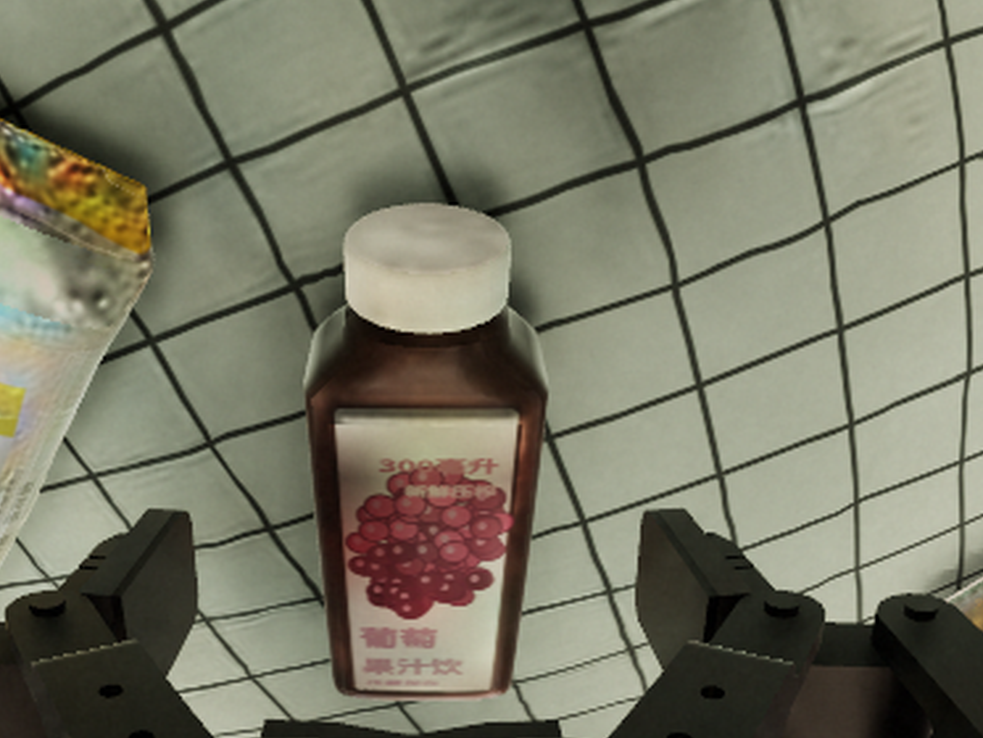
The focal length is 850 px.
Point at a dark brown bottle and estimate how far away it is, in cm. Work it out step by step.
Location: (433, 596)
Edges: (314, 502), (534, 502)
Size in pixels = 534 - 314 = 220 px
Real size ≈ 5.5 cm
Depth = focal length × real size / size in pixels = 850 × 5.5 / 220 = 21.2 cm
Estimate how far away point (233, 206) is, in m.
0.21
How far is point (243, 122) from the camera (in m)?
0.20
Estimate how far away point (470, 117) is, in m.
0.20
